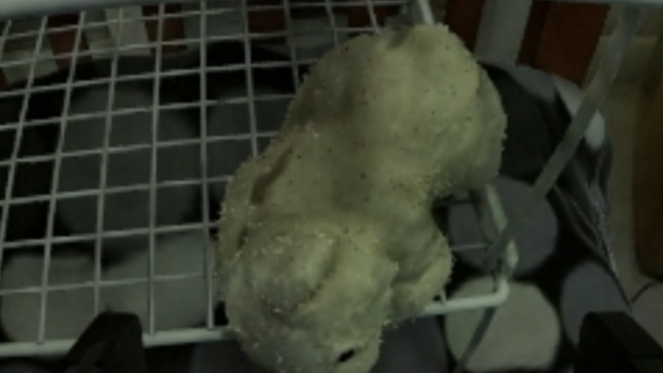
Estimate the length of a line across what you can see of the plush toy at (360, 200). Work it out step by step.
Real size ≈ 9.2 cm
Edge pixels: (273, 139), (450, 264)
Apparent size = sqrt((450 - 273)^2 + (264 - 139)^2) = 217 px
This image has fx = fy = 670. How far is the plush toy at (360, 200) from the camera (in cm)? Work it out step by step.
Distance = focal length * real size / apparent size = 670 * 9.2 / 217 = 28.4 cm
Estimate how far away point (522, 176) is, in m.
0.55
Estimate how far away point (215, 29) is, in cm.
194.1
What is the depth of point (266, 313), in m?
0.23
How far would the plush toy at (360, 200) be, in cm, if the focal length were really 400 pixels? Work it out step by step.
Distance = focal length * real size / apparent size = 400 * 9.2 / 217 = 17.0 cm
